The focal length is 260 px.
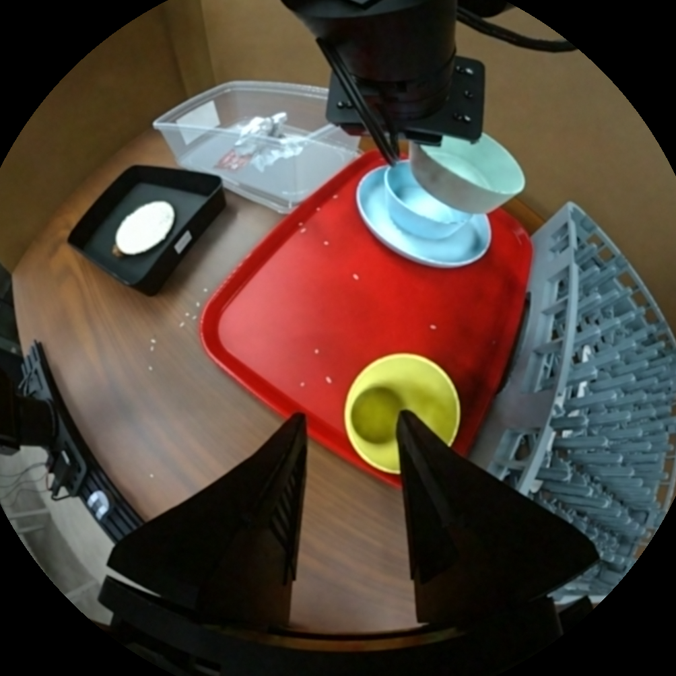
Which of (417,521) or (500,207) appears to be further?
(500,207)

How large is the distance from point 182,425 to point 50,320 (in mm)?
342

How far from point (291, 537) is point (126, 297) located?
346 mm

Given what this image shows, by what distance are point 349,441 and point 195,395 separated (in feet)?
0.522

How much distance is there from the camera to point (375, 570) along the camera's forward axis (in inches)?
7.31

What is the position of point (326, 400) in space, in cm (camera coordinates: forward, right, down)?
(23.4, -1.1, 5.7)

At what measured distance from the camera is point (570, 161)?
0.760 feet

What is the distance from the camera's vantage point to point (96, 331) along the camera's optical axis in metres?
0.241

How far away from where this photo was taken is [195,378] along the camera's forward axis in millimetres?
236

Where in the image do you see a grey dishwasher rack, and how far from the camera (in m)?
[592,281], 0.261 m

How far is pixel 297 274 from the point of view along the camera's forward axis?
10.71 inches

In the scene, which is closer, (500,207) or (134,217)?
(134,217)

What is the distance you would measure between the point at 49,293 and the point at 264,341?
45.8 centimetres

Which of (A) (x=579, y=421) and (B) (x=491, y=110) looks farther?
(B) (x=491, y=110)

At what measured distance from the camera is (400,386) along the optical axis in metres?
0.217

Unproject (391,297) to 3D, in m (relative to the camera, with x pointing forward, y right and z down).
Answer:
(0.270, 0.057, -0.043)

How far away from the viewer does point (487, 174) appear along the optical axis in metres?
0.213

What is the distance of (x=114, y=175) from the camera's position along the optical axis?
34.4 centimetres
